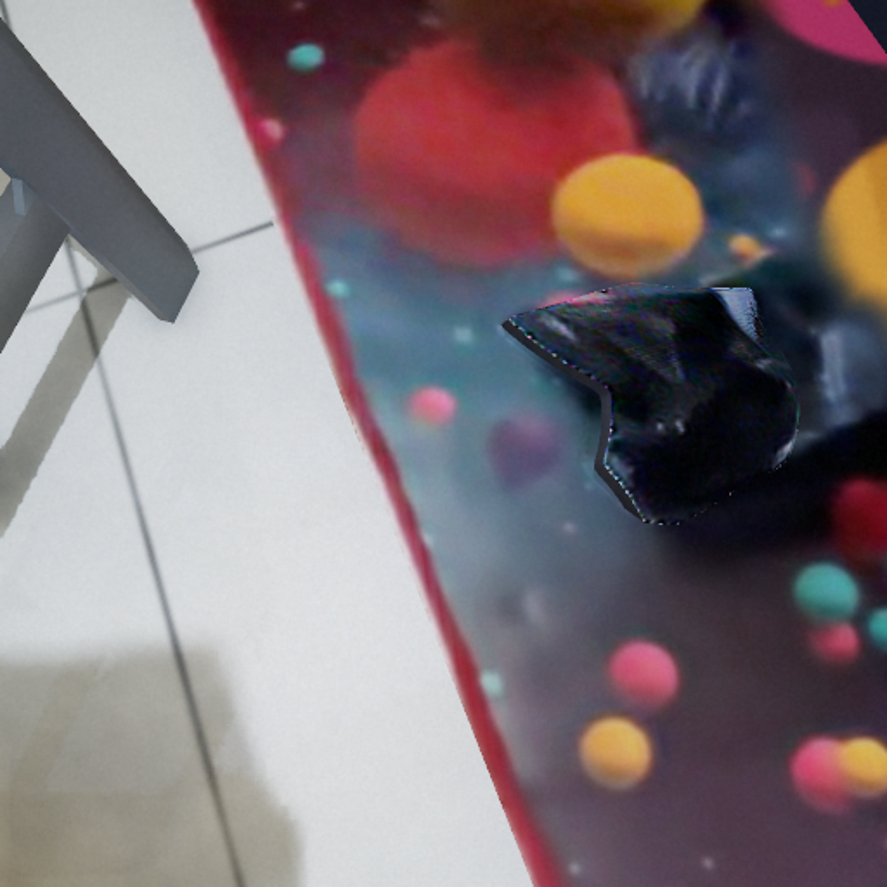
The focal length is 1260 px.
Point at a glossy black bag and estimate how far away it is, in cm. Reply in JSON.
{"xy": [673, 406], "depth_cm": 55.2}
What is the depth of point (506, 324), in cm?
61.7
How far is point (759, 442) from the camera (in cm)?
56.2
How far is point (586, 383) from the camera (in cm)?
59.6
